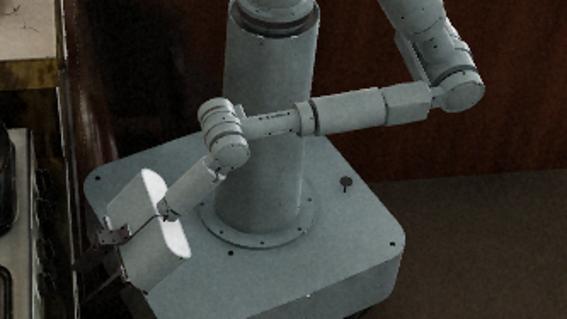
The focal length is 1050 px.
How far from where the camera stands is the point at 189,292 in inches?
79.83

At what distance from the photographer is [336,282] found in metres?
2.078

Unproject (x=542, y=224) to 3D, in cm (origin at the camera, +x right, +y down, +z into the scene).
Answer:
(65.2, 16.5, 271.5)

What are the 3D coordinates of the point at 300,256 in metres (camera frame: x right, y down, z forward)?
(0.034, 0.196, 2.117)

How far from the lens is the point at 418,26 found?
4.601 ft

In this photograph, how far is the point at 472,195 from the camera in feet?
9.082

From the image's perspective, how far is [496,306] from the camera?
8.242 feet

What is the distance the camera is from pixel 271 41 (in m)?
1.802

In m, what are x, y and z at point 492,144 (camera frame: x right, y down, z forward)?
(0.535, -0.038, 2.748)

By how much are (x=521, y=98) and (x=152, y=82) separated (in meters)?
0.922

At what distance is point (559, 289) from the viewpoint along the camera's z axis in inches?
101.06

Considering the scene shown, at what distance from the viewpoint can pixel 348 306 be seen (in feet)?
7.117

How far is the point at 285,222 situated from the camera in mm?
2144
